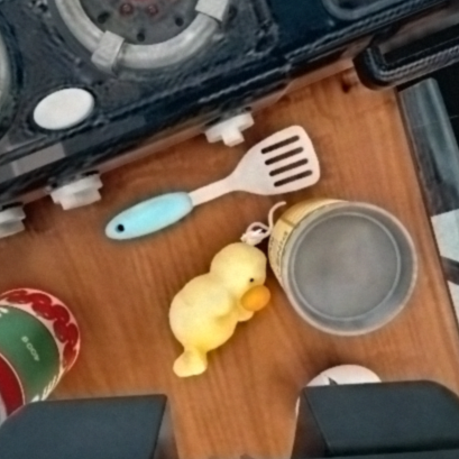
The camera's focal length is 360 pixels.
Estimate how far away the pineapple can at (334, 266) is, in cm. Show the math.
Real span ≈ 7.2 cm
Endpoints: (271, 266), (417, 266)
Apparent span = 417 - 271 = 146 px
Distance = focal length * real span / apparent span = 360 * 7.2 / 146 = 17.8 cm
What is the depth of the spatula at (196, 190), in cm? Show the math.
Real span ≈ 12.2 cm
Endpoints: (113, 218), (313, 151)
Apparent span = sqrt((313 - 113)^2 + (218 - 151)^2) = 211 px
Distance = focal length * real span / apparent span = 360 * 12.2 / 211 = 20.8 cm
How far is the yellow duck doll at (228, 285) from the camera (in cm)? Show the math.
Real span ≈ 3.5 cm
Endpoints: (210, 268), (255, 310)
Apparent span = sqrt((255 - 210)^2 + (310 - 268)^2) = 62 px
Distance = focal length * real span / apparent span = 360 * 3.5 / 62 = 20.3 cm
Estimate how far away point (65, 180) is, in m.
0.19
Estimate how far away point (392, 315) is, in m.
0.18
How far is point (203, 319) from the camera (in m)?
0.19
